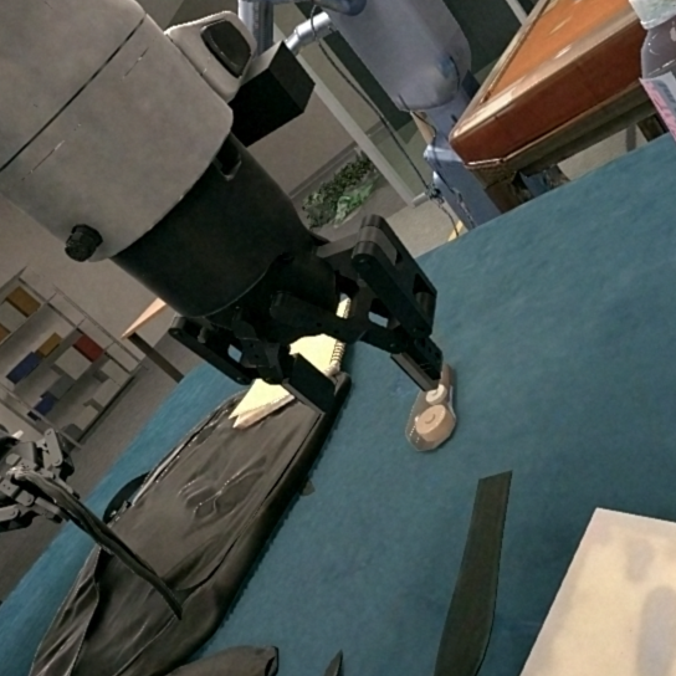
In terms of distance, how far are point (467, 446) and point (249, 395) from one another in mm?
372

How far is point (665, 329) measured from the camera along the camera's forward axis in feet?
1.158

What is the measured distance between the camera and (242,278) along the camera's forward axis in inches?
9.45

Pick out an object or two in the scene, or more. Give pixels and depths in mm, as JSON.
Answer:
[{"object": "black backpack", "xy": [183, 594], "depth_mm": 525}, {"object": "correction tape dispenser", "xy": [425, 416], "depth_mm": 441}]

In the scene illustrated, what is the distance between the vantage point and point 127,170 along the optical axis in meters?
0.200

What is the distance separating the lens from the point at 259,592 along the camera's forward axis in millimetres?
459

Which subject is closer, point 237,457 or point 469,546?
point 469,546

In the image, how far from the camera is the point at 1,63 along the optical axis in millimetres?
177

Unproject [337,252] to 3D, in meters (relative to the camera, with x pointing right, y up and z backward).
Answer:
(0.000, 0.037, -0.252)

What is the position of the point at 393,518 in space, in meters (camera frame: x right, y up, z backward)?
(0.038, -0.125, -0.407)

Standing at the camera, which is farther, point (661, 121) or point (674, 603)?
point (661, 121)

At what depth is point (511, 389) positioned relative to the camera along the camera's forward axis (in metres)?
0.418

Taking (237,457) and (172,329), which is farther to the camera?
(237,457)

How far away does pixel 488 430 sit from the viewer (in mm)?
402

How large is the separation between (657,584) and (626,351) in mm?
157

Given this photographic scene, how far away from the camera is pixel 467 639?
0.966ft

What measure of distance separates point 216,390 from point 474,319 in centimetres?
57.3

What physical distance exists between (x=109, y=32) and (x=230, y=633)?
1.354 ft
